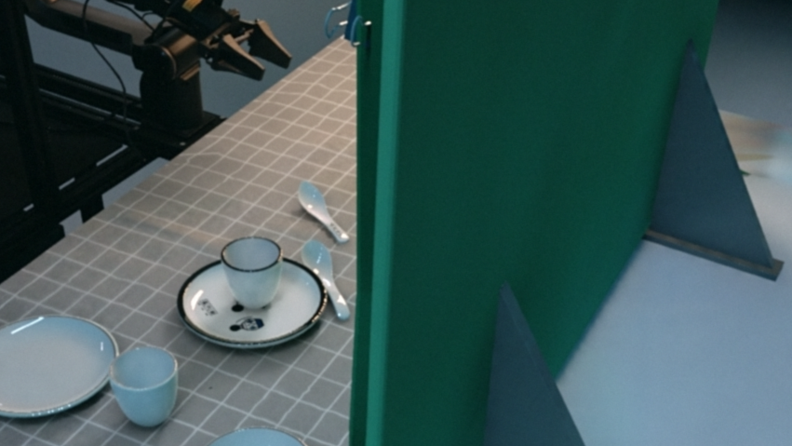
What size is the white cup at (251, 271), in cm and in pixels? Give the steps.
Actual span ≈ 9.1 cm
Opposite edges: (251, 236), (251, 307)
Span in the image = 307 - 236 = 71 px
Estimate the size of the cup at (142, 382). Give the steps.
Actual span ≈ 8.8 cm
Opposite edges: (142, 346), (142, 425)
Span in the image = 425 - 346 = 79 px
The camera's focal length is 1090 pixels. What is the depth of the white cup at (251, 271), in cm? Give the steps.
Distance = focal length × actual span / span in the image = 1090 × 9.1 / 71 = 139.7 cm
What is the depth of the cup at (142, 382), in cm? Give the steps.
Distance = focal length × actual span / span in the image = 1090 × 8.8 / 79 = 121.4 cm
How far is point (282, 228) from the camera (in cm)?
155.8
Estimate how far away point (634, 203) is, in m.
1.419
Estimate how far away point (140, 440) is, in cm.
122.3
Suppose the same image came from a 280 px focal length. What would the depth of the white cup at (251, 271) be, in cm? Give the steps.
Distance = focal length × actual span / span in the image = 280 × 9.1 / 71 = 35.9 cm
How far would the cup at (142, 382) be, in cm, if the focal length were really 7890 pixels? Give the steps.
Distance = focal length × actual span / span in the image = 7890 × 8.8 / 79 = 878.9 cm
